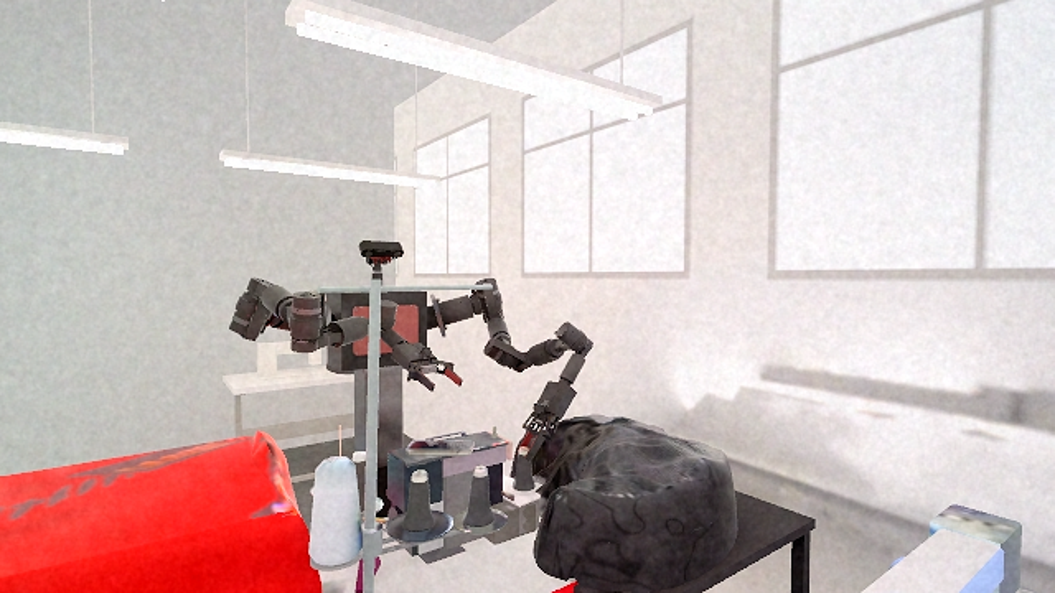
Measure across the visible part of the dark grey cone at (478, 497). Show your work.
Real size ~ 12.1 cm
Endpoints: (478, 466), (478, 526)
Size in pixels = 526 - 466 = 60 px
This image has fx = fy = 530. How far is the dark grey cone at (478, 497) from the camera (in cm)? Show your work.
Depth = focal length * real size / size in pixels = 530 * 12.1 / 60 = 106.9 cm
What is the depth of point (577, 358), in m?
1.560
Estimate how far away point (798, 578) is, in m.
1.521
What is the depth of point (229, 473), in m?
1.013
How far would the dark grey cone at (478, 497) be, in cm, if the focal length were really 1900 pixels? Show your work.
Depth = focal length * real size / size in pixels = 1900 * 12.1 / 60 = 383.2 cm
